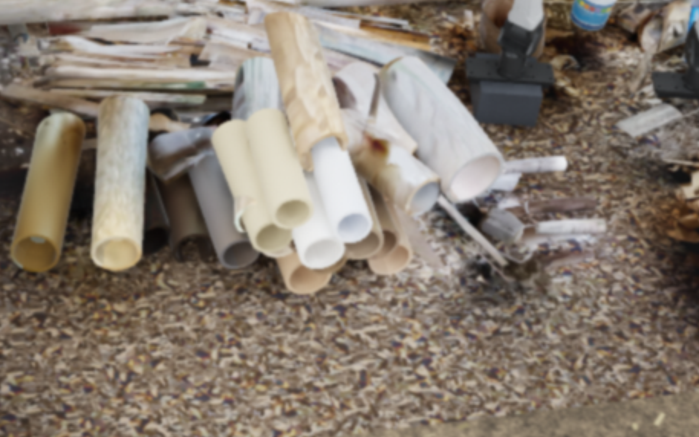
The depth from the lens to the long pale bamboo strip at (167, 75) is 13.5 feet.
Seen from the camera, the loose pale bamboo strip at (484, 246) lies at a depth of 13.2 feet.
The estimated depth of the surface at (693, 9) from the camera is 14.9 feet.
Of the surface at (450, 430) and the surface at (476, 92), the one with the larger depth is the surface at (476, 92).
